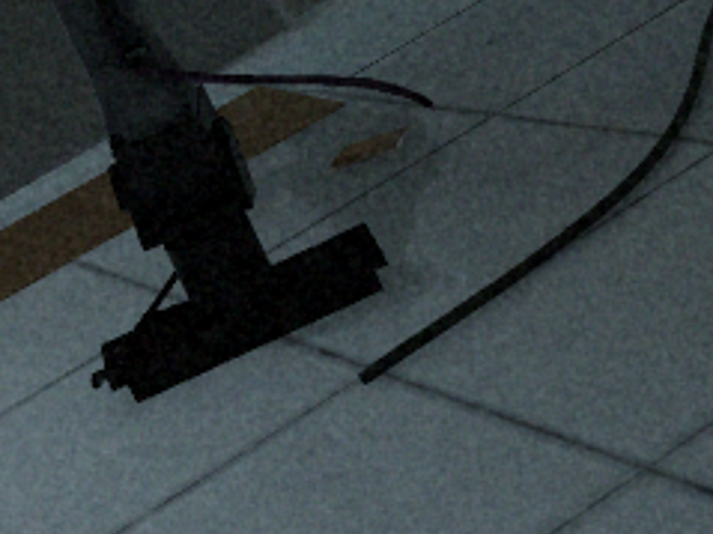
What is the distance between the camera and the dark cable at (708, 31) (centimetres)? No need to be exact. Don't use digits. one hundred seventy-five centimetres
Is pixel (219, 79) nearer the camera than pixel (108, 213) is? Return a boolean. true
Distance between pixel (192, 356) and pixel (219, 79) please
Report lengths in centimetres. No need to be exact. Don't use digits. nineteen centimetres
Give an estimate of the distance between pixel (255, 108) and the dark cable at (708, 31). Report lengths in centimetres. No need to be exact. Don't use digits. fifty-one centimetres
the depth at pixel (255, 108) (centimetres)? No need to be exact. Don't use digits. two hundred ten centimetres
Range to pixel (192, 356) (centimetres)? No need to be exact. Don't use digits. one hundred fifty-five centimetres
What's the distance to pixel (398, 350) from the camera position (centimetres)? No need to be exact. Don't use digits. one hundred forty-three centimetres
